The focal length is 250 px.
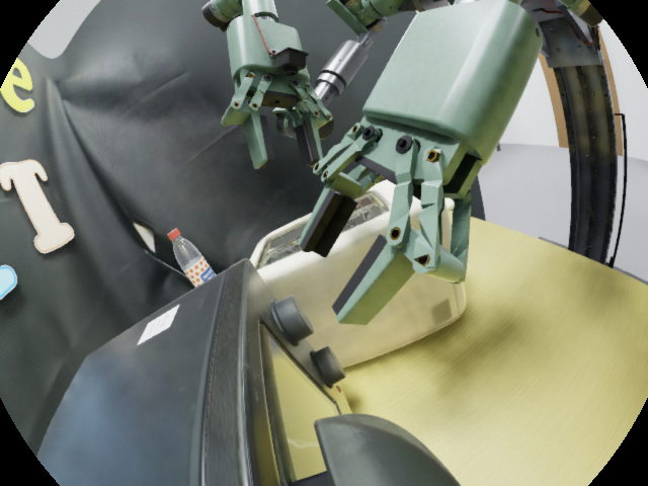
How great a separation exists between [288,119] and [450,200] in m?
0.387

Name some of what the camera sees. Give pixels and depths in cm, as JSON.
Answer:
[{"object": "clear water bottle", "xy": [197, 262], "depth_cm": 52.0}]

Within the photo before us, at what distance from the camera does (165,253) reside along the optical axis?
0.802m

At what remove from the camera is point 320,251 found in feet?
0.621

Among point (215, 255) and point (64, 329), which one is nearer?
point (64, 329)

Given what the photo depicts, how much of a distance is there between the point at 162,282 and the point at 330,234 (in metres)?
0.801

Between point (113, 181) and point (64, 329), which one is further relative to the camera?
point (113, 181)

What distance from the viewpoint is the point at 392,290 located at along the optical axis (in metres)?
0.123

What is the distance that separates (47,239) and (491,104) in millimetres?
794

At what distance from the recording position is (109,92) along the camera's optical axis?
0.516m

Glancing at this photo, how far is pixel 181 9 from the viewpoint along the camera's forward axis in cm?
44.3

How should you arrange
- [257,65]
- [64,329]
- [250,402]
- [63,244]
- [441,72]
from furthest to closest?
[63,244] → [64,329] → [257,65] → [441,72] → [250,402]

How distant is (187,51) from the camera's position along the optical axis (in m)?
0.516

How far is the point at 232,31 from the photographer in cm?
20.1

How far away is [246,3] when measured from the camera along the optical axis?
8.55 inches

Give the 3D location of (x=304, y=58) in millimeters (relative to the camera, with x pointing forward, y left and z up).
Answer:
(205, 20, 190)

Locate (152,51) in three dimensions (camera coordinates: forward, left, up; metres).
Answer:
(0.483, 0.550, 0.615)

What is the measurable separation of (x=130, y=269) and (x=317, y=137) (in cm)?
78.5
